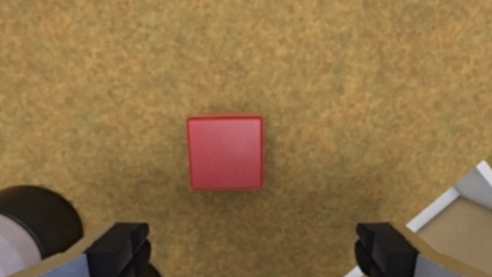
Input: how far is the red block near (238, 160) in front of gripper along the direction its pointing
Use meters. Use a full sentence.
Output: In the gripper's forward direction, the gap from the tips to the red block near (238, 160) measures 0.022 m.
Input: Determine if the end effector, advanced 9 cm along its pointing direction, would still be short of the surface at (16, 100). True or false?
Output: False.
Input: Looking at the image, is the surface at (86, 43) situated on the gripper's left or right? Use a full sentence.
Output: From the hand's current position, the surface at (86, 43) is to the left.
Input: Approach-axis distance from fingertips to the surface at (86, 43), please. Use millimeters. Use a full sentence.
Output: In the pointing direction, the distance still to close between the jaws and the surface at (86, 43) is 56 mm.
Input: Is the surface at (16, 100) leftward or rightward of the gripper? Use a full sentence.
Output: The surface at (16, 100) is positioned to the gripper's left.
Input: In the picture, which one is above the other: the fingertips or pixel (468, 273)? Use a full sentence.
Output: In the picture, the fingertips are above pixel (468, 273).
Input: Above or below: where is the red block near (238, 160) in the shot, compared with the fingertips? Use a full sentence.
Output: In the shot, the red block near (238, 160) is above the fingertips.
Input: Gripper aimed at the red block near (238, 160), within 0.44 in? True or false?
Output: False.
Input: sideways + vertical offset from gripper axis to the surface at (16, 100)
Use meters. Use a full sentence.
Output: To center the surface at (16, 100) on the tool axis, the gripper moves 0.144 m left and 0.051 m up.
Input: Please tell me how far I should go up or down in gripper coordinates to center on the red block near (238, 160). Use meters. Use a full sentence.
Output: The up/down offset of the red block near (238, 160) from the tool axis, in the end effector's frame, is 0.023 m up.
